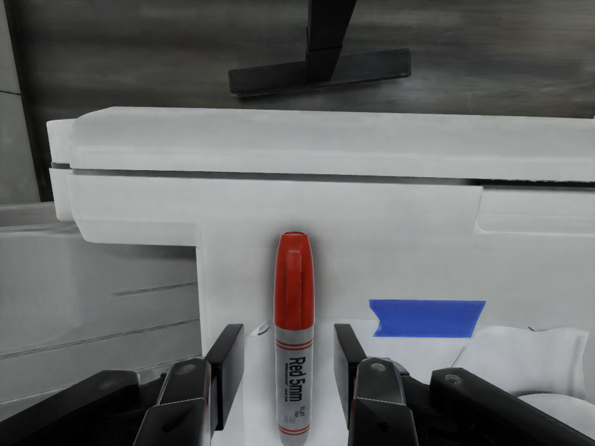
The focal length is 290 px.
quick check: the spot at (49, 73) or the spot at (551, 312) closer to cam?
the spot at (551, 312)
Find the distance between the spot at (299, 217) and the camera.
155 millimetres
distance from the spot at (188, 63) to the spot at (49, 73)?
516 millimetres
